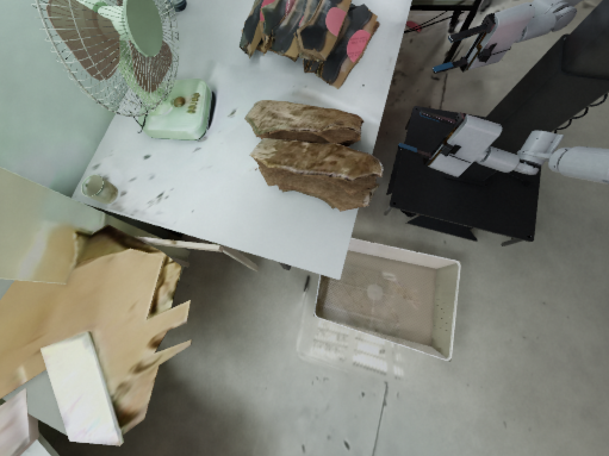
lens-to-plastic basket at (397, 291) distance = 58.9in
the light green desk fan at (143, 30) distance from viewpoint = 22.7in
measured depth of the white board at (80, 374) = 27.0in
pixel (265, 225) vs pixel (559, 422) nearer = pixel (265, 225)
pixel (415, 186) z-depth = 52.7in
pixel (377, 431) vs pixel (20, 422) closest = pixel (20, 422)
